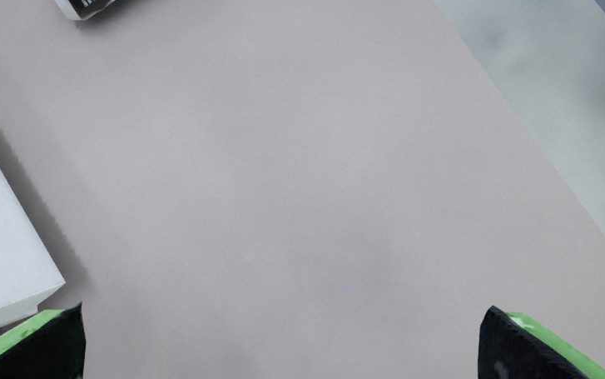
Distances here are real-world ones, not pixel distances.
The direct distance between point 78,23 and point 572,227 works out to 329 millimetres.
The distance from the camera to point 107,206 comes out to 255 millimetres.
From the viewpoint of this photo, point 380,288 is 253 millimetres away.
